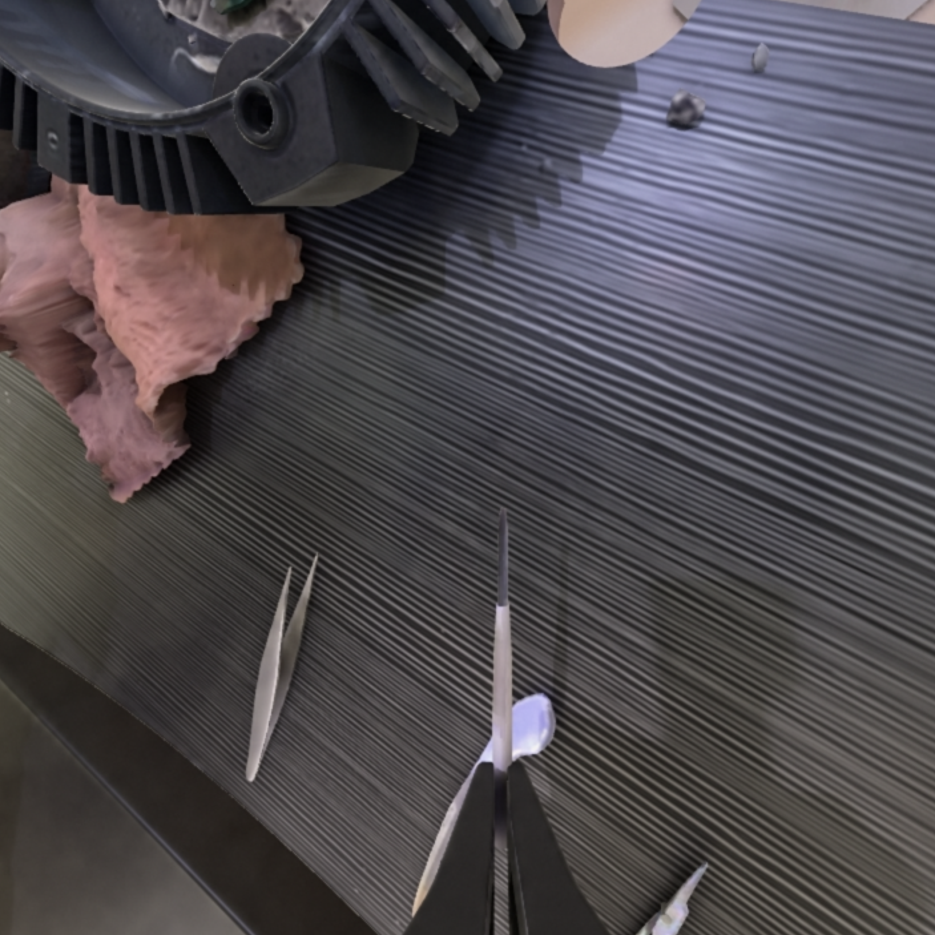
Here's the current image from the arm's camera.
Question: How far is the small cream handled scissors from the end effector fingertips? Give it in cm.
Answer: 8.4 centimeters

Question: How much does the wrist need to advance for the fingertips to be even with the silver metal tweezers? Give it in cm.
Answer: 6.8 centimeters

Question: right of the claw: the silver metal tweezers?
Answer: no

